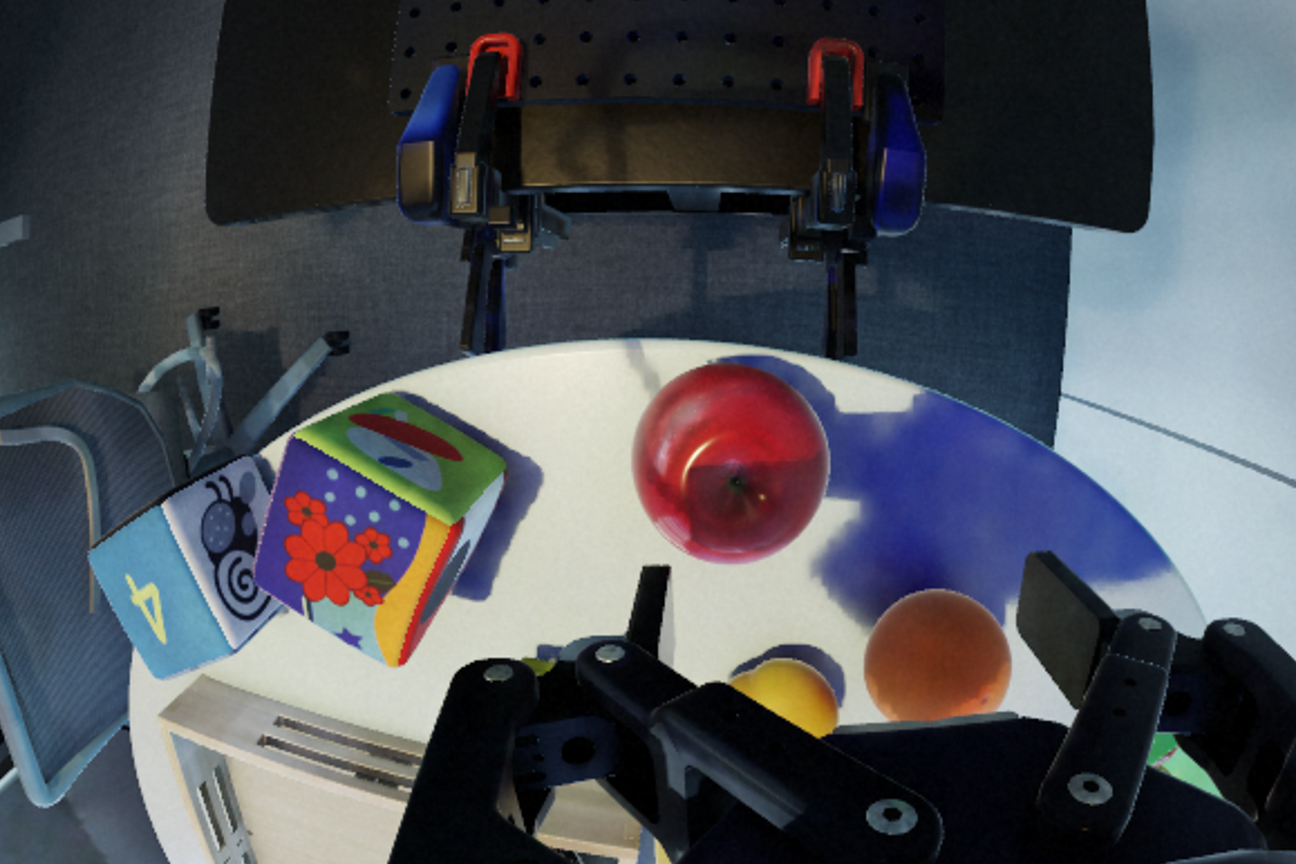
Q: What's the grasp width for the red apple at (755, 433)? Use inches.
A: 3.0 in
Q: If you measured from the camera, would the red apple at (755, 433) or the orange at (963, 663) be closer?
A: The red apple
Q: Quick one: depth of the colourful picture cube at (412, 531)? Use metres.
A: 0.226 m
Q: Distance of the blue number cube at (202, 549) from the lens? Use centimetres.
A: 23.9 cm
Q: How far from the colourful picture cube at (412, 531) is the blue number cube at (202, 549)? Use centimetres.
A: 12.3 cm
